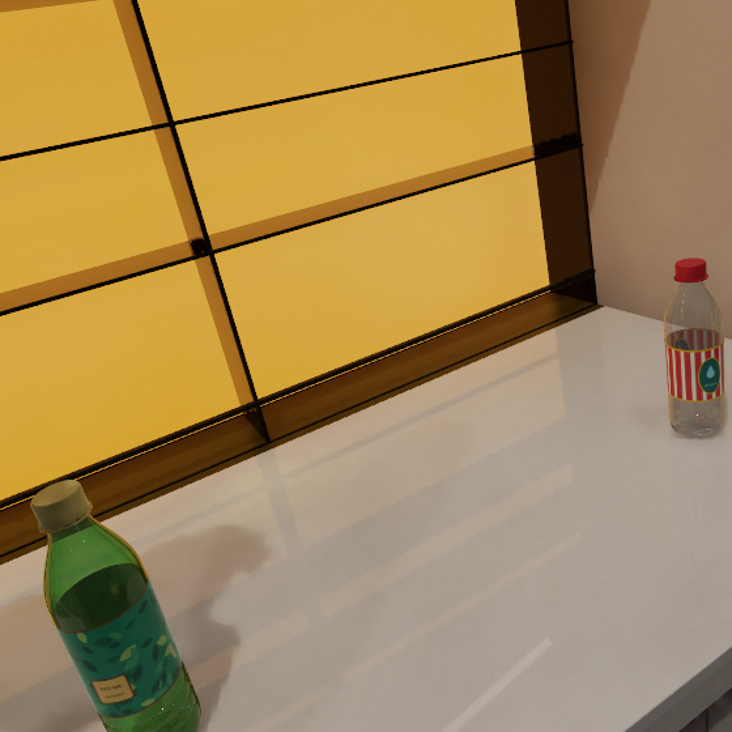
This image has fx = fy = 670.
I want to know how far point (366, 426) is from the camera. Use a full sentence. From the viewpoint of this photo, point (366, 426) is 0.915 m away.
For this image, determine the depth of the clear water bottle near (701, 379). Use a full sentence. The clear water bottle near (701, 379) lies at roughly 0.682 m from the camera.
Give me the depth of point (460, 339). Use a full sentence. The depth of point (460, 339) is 1.124 m.
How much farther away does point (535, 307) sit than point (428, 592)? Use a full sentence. Along the depth axis, point (535, 307) lies beyond point (428, 592) by 0.574 m.
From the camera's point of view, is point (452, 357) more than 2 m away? no
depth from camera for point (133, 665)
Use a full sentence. In this image, the depth of point (133, 665) is roughly 0.475 m.
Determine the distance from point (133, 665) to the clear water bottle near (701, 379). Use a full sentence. A straight line from point (133, 665) to the clear water bottle near (701, 379) would be 0.576 m long.
